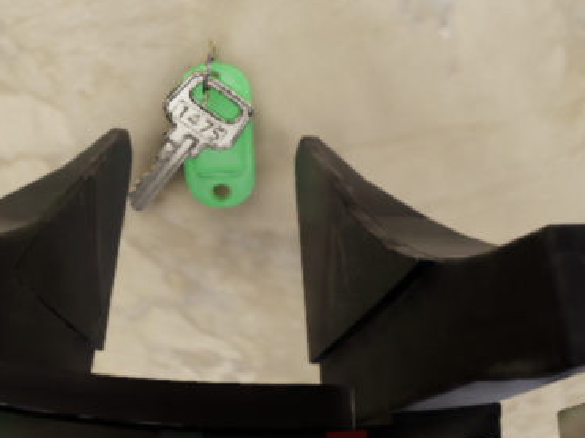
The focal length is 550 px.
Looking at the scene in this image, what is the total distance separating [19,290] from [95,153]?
2.07 inches

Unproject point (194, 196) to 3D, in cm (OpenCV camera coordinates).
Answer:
(-3.1, -0.7, 17.5)

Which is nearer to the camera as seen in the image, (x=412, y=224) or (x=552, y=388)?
(x=412, y=224)

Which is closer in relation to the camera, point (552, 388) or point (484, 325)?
point (484, 325)

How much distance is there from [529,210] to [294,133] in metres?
0.097

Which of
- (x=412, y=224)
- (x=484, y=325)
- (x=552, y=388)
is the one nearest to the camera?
(x=484, y=325)

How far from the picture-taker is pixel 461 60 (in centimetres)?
16.1

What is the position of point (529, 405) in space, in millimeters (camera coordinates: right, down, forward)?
(131, 105, 277)

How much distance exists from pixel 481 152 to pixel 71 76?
135mm

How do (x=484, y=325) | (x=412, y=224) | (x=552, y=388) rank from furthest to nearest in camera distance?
(x=552, y=388), (x=412, y=224), (x=484, y=325)

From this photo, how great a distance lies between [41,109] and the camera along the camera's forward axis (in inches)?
6.14

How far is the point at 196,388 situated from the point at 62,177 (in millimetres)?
81

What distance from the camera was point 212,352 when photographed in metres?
0.223

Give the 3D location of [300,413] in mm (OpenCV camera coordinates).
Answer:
(1, 13, 34)

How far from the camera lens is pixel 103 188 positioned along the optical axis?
4.72 inches

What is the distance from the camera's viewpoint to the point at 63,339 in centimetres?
9.9

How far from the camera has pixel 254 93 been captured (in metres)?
0.161

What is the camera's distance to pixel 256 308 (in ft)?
0.689

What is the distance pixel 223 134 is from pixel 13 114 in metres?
0.068

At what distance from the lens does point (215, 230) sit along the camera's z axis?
188 millimetres

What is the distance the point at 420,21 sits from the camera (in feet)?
0.501

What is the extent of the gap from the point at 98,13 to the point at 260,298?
0.387 ft
